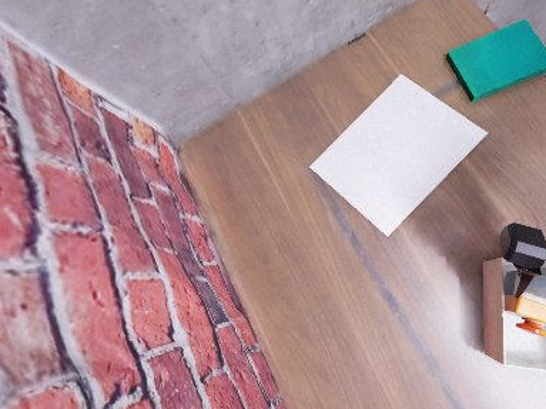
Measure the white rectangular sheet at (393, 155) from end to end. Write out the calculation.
Actual size ≈ 28.1 cm
Edge pixels: (348, 202), (444, 103)
Size in pixels = √((444 − 348)² + (202 − 103)²) = 138 px
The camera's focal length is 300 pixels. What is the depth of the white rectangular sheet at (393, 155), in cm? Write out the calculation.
Depth = focal length × actual size / size in pixels = 300 × 28.1 / 138 = 61.1 cm
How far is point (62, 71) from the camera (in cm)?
45.3
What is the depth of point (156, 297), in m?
0.394
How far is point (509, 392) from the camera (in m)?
0.485
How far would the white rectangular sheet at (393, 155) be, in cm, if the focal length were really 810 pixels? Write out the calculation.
Depth = focal length × actual size / size in pixels = 810 × 28.1 / 138 = 164.9 cm
